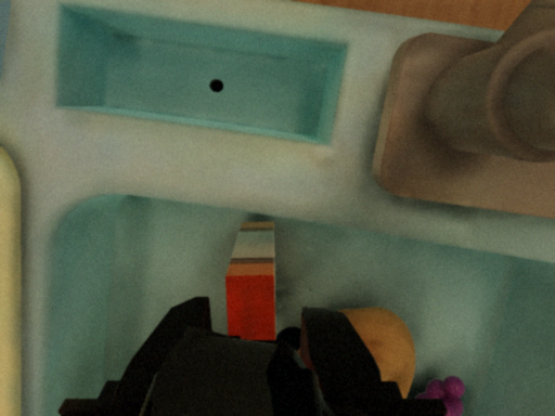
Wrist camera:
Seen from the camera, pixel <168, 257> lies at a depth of 20.8 centimetres.
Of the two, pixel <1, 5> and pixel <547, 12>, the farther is pixel <1, 5>.
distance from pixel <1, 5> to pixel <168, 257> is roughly 12.2 centimetres
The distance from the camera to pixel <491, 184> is 13.4 centimetres.
